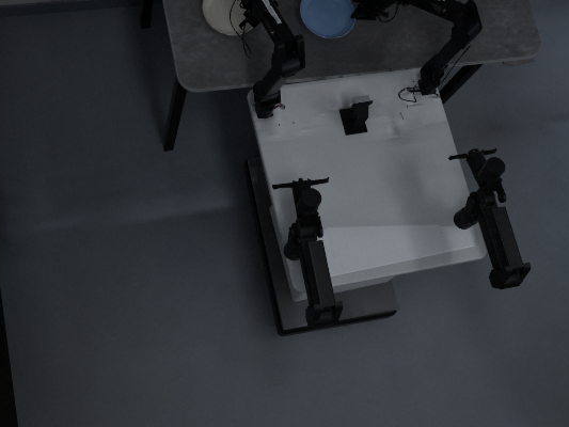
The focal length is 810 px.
Operator: How much distance separates the camera from the surface at 351,152 in m? No need to be exact.
Robot: Roughly 2.8m from the viewpoint.
Operator: How much more distant from the viewpoint is the surface at 176,84 than the surface at 316,266 in m? No need to be exact.
Robot: The surface at 176,84 is farther by 0.5m.
Operator: More than 2m between the camera and the surface at 239,31? Answer yes or no.
Robot: Yes.
Operator: What's the depth to the surface at 190,30 in m? No need to be exact.
Robot: Its depth is about 2.8m.
Operator: What is the direct line distance between the surface at 176,84 and the surface at 351,152 in m? No need to be exact.
Robot: Around 0.7m.
Operator: Camera-to-surface at 372,9 range in m? No need to be exact.
Robot: About 2.7m from the camera.
Operator: distance from camera to the surface at 509,257 in m? No need to be exact.
Robot: Maybe 2.5m.
